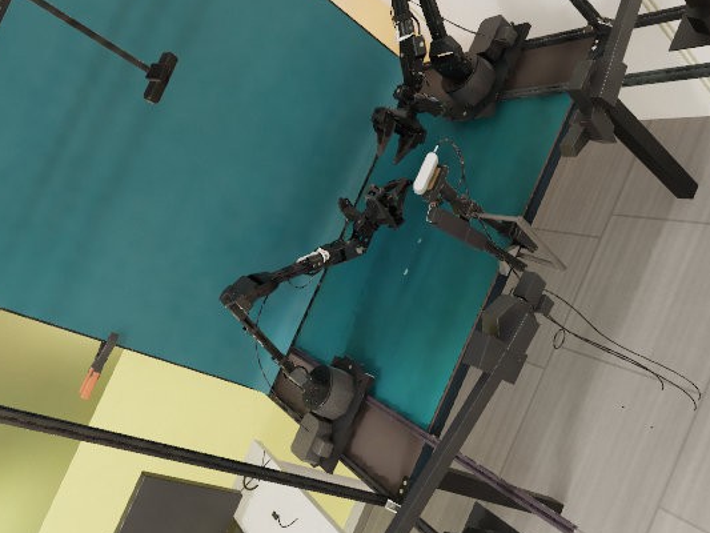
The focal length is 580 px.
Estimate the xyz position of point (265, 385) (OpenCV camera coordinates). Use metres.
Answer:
(-0.289, 0.387, 1.854)

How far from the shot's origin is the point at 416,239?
5.297 ft

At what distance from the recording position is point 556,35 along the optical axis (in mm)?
1475

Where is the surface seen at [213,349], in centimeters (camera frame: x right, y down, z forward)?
(-43.8, 25.9, 177.5)

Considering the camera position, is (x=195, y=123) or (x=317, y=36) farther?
(x=317, y=36)

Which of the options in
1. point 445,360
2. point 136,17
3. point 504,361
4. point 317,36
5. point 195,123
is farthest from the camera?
point 317,36

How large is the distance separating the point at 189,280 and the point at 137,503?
2.084ft

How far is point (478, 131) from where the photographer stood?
1591 mm

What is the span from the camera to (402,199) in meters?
1.512

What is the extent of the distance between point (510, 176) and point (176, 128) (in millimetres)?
915

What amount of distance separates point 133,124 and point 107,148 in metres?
0.096

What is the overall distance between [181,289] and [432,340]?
764 millimetres

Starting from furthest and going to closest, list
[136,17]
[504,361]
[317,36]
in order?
[317,36] → [136,17] → [504,361]

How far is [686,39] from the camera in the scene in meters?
1.165

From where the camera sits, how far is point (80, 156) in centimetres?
149.7

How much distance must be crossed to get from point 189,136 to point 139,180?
0.621 ft

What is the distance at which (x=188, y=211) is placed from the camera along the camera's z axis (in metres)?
1.666

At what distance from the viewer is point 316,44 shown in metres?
1.794

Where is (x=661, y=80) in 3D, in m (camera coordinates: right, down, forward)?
(0.624, -0.378, 1.196)

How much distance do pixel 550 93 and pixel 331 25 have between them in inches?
29.32

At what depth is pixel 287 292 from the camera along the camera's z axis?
73.68 inches

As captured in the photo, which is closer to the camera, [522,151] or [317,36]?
[522,151]

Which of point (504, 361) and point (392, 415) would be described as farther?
point (392, 415)
